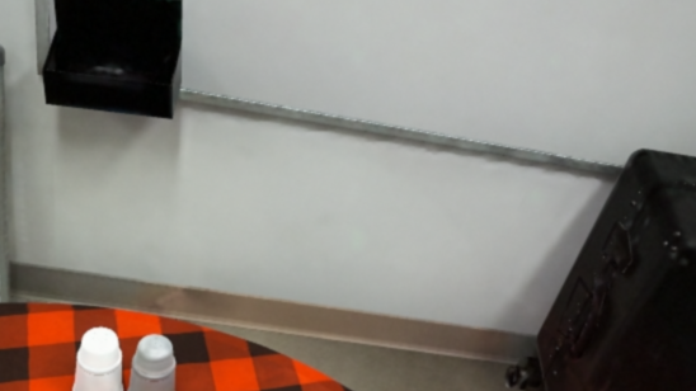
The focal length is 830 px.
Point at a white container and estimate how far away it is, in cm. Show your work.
Location: (97, 363)
Opposite edges: (76, 368), (121, 368)
Apparent size = 121 - 76 = 45 px
Physical size ~ 3.7 cm
Depth = focal length * physical size / apparent size = 830 * 3.7 / 45 = 68.2 cm
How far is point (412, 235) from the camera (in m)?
1.69
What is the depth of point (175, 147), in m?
1.55
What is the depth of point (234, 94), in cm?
145.9
